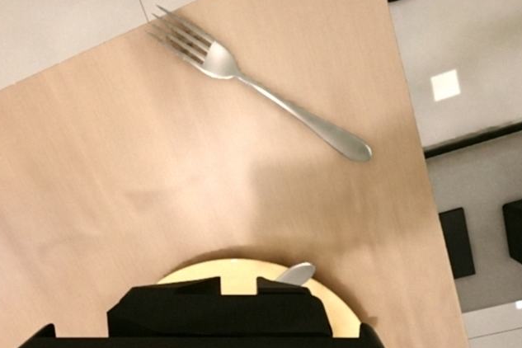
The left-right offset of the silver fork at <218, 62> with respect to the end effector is 1.9 centimetres left.
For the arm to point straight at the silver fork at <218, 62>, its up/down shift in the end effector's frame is 14.1 centimetres up.
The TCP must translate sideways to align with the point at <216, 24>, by 1.9 centimetres left.
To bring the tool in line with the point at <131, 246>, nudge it left.
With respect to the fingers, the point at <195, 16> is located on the left.
